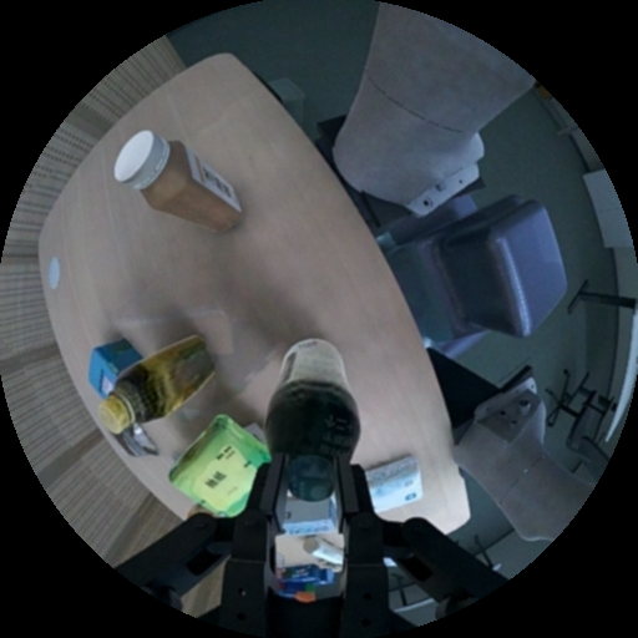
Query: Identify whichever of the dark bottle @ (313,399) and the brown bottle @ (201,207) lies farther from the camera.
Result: The brown bottle.
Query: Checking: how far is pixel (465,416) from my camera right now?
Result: Roughly 296 mm.
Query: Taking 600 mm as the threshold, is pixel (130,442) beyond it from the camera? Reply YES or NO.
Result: NO.
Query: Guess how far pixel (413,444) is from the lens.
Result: Roughly 304 mm.
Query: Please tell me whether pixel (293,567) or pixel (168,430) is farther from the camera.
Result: Pixel (293,567).
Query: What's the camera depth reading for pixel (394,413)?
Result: Roughly 293 mm.
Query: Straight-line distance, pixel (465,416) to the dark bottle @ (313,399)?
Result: Roughly 329 mm.
